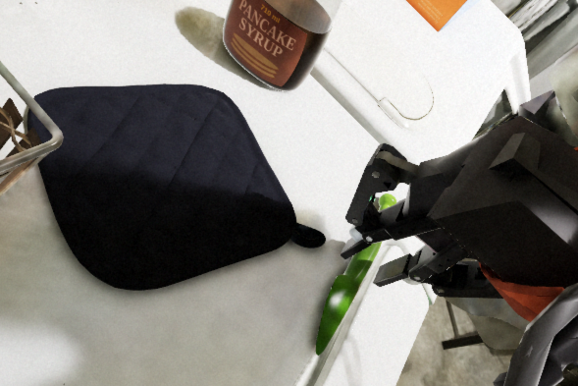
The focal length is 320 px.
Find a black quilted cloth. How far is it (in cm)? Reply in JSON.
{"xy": [138, 217], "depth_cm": 22.6}
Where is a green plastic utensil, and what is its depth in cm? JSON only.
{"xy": [356, 269], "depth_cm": 27.8}
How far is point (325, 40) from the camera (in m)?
0.301
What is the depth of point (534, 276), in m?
0.097
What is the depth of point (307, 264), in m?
0.274
